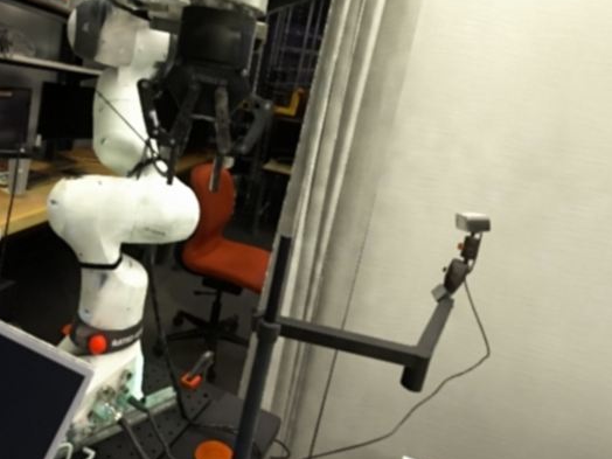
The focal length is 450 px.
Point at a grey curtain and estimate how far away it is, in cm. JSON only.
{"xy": [342, 137], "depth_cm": 122.4}
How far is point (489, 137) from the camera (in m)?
1.14
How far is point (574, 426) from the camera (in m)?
1.17
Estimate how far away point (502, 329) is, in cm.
118.0
